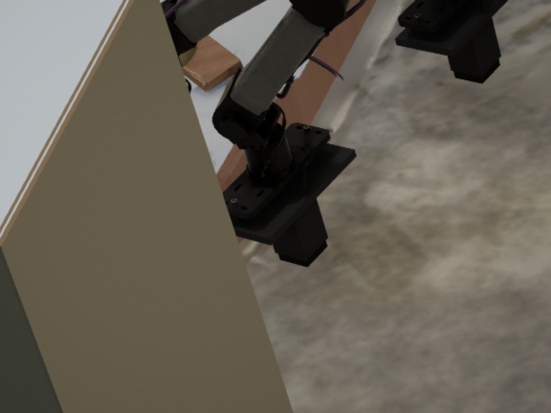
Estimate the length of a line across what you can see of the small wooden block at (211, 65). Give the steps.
Physical size ≈ 7.3 cm
Edges: (196, 85), (225, 48)
Apparent size = √((225 - 196)² + (85 - 48)²) = 47 px
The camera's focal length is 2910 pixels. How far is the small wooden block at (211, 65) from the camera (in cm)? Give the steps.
Depth = focal length × physical size / apparent size = 2910 × 7.3 / 47 = 452.0 cm
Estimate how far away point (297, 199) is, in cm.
406.9
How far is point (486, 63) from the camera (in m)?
4.38
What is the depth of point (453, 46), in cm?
427.0
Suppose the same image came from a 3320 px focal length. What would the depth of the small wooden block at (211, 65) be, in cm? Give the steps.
Depth = focal length × physical size / apparent size = 3320 × 7.3 / 47 = 515.7 cm
